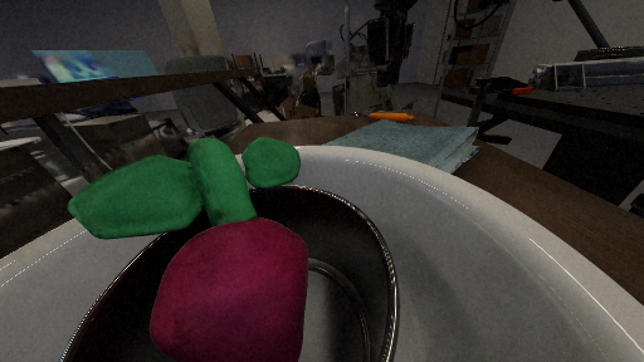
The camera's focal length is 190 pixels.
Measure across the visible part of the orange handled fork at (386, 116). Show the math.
Actual span ≈ 14.8 cm
Edge pixels: (351, 115), (413, 118)
Apparent span = √((413 - 351)² + (118 - 115)²) = 62 px
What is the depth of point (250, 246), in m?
0.07
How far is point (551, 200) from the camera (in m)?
0.18
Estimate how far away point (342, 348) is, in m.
0.09
